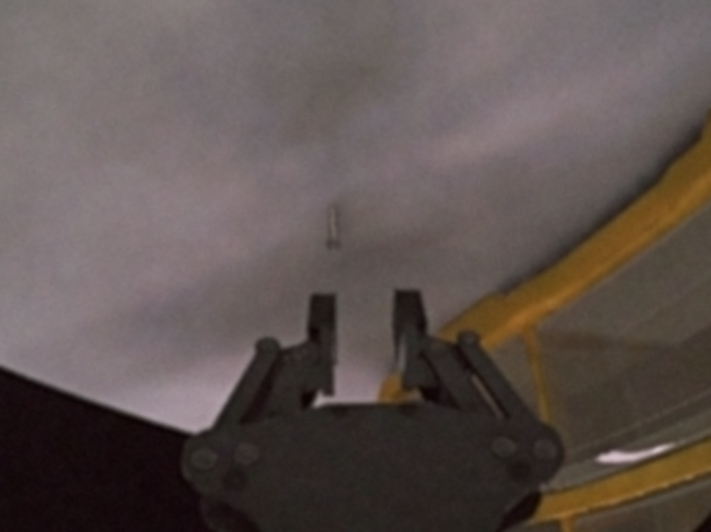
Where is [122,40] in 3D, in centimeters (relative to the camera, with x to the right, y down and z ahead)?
(-6.5, -6.1, 12.9)

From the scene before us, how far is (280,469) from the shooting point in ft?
0.375

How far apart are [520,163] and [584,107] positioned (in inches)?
1.28

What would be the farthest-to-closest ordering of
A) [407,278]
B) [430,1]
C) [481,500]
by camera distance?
[407,278], [430,1], [481,500]

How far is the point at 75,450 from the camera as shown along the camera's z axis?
1.572m

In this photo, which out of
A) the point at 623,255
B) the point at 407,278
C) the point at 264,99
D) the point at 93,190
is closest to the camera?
the point at 264,99

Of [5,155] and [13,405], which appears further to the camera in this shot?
[13,405]

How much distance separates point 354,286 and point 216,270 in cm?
6.5

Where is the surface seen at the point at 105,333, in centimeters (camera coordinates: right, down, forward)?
(-14.4, 4.1, 28.7)

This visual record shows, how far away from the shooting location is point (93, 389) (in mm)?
370

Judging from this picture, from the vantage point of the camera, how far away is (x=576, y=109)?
0.541ft

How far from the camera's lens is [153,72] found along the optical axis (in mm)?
141

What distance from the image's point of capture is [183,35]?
0.131 metres

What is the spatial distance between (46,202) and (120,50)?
84 mm

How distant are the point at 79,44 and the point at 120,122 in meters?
0.032

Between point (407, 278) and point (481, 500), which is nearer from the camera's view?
point (481, 500)

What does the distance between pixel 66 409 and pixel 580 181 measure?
181.9 cm

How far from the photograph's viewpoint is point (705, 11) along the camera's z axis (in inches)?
5.04

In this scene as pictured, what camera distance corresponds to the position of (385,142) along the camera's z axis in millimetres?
174

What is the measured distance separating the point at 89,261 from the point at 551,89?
0.202 m

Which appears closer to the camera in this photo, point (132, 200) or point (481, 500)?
point (481, 500)

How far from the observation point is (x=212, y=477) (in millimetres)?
111

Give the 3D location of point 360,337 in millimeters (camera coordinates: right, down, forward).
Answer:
(3, 42, 309)
